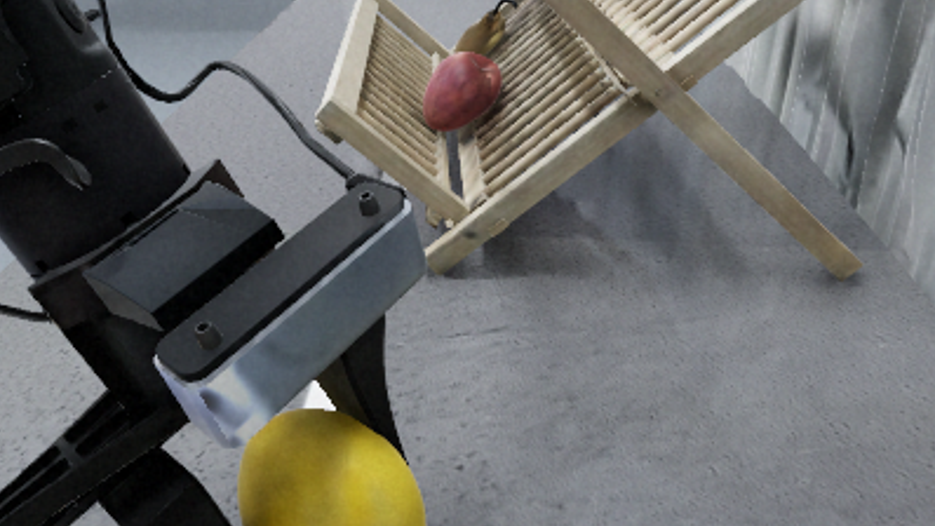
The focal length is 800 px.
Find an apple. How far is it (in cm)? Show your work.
Location: (454, 78)
Endpoints: (426, 124), (490, 59)
Span in the image = sqrt((490 - 426)^2 + (124 - 59)^2) = 91 px
Actual span: about 7.5 cm
Distance from the camera = focal length * actual span / span in the image = 800 * 7.5 / 91 = 65.9 cm
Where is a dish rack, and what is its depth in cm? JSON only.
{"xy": [391, 76], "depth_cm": 70.3}
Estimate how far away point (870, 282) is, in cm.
54.1
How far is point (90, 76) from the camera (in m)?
0.220
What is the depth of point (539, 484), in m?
0.380
